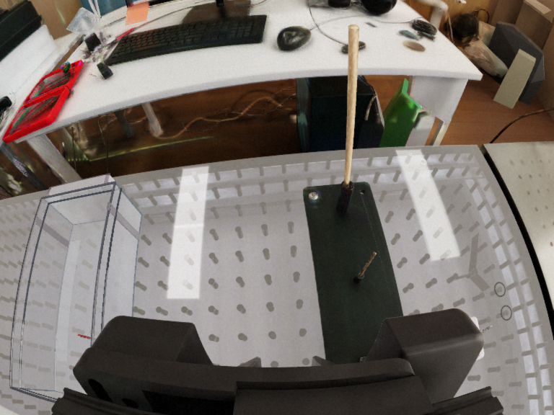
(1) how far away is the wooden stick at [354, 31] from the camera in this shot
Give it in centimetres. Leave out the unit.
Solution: 12.5
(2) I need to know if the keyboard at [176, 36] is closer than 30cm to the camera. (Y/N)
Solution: N
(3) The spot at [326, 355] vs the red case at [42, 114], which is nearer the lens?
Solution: spot at [326, 355]
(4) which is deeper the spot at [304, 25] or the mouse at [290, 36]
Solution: spot at [304, 25]
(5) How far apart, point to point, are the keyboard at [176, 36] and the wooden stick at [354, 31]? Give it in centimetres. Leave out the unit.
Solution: 67.5
